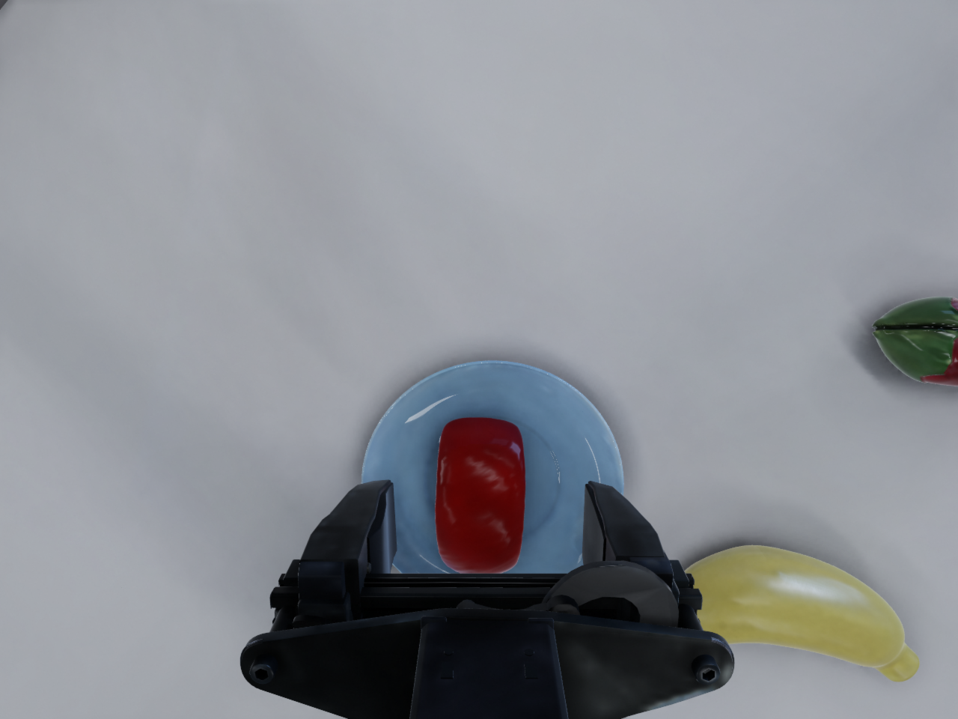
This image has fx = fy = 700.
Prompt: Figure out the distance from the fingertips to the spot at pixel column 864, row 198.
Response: About 167 mm from the spot at pixel column 864, row 198.

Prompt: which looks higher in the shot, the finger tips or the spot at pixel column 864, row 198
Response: In the shot, the spot at pixel column 864, row 198 appears higher than the finger tips.

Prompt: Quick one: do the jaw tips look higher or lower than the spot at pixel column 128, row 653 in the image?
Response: In the image, the jaw tips appear higher than the spot at pixel column 128, row 653.

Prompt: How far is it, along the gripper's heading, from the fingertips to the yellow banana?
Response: 19 mm or so.

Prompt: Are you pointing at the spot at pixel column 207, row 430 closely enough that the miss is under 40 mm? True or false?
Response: false

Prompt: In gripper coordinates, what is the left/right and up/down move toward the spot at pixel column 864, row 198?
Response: Move the gripper 129 mm right and 91 mm up.

